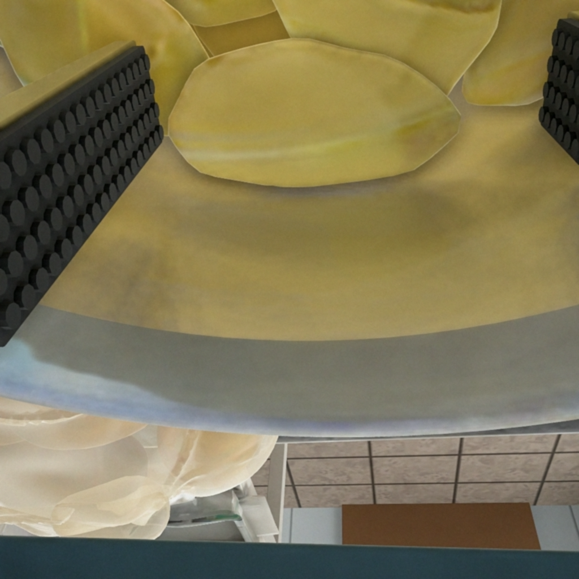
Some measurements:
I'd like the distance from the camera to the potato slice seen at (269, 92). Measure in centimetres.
13
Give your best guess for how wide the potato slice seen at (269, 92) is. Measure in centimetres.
4
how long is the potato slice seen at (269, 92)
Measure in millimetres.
68
